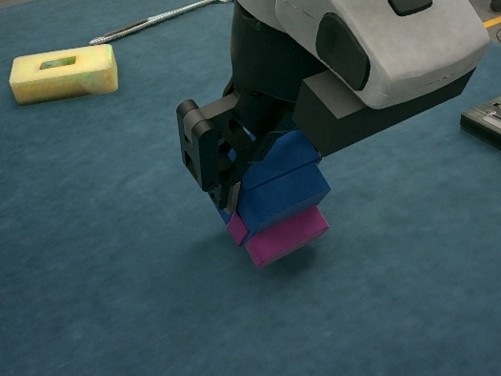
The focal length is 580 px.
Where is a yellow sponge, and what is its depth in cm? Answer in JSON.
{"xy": [83, 64], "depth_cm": 65.9}
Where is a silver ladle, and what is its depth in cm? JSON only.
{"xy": [119, 33], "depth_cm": 78.3}
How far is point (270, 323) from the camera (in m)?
0.392
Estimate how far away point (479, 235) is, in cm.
44.8
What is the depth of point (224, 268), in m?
0.435
